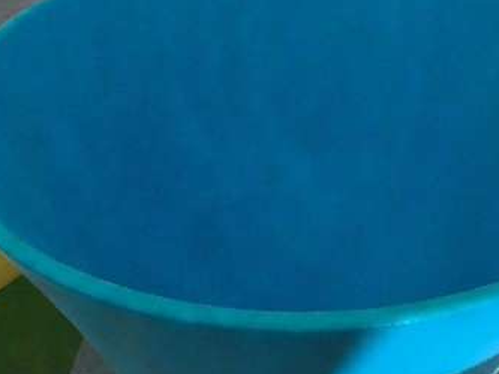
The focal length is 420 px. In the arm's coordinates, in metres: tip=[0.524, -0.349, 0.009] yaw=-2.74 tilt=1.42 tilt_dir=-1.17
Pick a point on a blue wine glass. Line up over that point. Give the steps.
Blue wine glass: pixel (186, 180)
Where the gripper would land: (305, 350)
Offset right in the picture ≈ -0.030 m
Offset up in the picture ≈ 0.018 m
Picture right, in the arm's axes = (cos(yaw), sin(yaw)) = (cos(-2.74), sin(-2.74)) = (-0.920, -0.391)
Picture up, in the arm's axes = (-sin(yaw), cos(yaw)) = (0.391, -0.920)
Move = offset right × picture right + offset up × picture up = -0.030 × (-0.920, -0.391) + 0.018 × (0.391, -0.920) = (0.035, -0.005) m
New position = tip + move = (0.524, -0.349) + (0.035, -0.005) = (0.559, -0.354) m
Length of the move = √(0.035² + (-0.005)²) = 0.035 m
Lined up before moving (within 0.02 m)? 0.035 ≥ 0.02, so no
